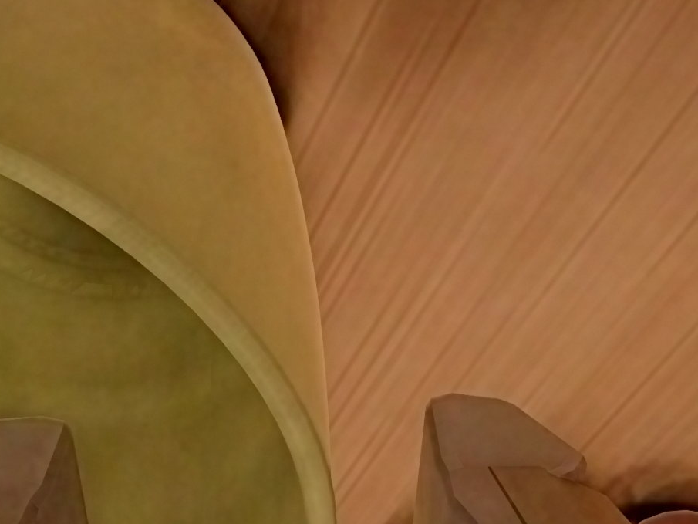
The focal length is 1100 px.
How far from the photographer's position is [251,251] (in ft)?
0.283

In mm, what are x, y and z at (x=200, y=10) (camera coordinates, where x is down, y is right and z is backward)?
(-27, -16, -117)

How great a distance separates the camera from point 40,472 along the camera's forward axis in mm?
83

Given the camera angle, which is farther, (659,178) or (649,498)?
(649,498)

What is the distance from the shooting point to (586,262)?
0.487ft

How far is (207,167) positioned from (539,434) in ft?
0.113

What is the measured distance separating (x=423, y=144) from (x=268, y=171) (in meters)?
0.043

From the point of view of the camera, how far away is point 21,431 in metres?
0.086

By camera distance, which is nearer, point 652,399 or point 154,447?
point 154,447

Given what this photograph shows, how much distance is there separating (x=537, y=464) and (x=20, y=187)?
8.8cm

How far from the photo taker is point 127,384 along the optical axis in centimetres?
14.4

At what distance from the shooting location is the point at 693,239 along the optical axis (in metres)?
0.144

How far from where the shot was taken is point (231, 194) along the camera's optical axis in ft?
0.291

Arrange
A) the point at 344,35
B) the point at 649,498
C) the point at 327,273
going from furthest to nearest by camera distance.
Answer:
the point at 649,498, the point at 327,273, the point at 344,35

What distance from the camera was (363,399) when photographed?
0.559 feet

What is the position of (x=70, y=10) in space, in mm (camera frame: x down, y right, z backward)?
(-22, -24, -93)

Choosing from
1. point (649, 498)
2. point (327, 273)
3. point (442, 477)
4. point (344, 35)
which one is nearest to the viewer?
point (442, 477)

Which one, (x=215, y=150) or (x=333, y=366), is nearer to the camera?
(x=215, y=150)

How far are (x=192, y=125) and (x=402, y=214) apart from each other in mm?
60

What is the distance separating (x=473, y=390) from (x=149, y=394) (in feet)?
0.167

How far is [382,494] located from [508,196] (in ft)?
0.210

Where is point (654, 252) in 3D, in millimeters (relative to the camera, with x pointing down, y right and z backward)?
(-1, 40, -146)

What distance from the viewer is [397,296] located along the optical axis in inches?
6.16
